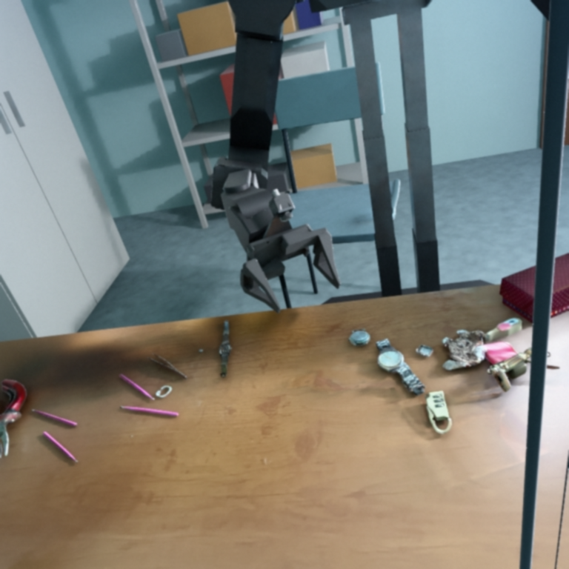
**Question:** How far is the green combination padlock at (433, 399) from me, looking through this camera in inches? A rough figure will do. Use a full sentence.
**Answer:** The distance from the camera to the green combination padlock at (433, 399) is 23 inches.

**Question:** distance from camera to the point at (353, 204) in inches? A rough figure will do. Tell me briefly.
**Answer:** The scene depth at the point at (353, 204) is 69 inches.

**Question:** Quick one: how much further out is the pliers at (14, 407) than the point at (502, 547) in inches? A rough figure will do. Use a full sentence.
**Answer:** How much farther the pliers at (14, 407) is than the point at (502, 547) from the camera: 12 inches.

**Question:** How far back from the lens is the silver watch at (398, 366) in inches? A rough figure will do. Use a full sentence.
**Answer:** The distance from the camera to the silver watch at (398, 366) is 26 inches.

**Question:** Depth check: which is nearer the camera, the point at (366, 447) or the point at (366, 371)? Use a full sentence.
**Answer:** Depth-wise, of the point at (366, 447) and the point at (366, 371), the nearer is the point at (366, 447).

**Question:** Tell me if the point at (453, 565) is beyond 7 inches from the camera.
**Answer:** Yes

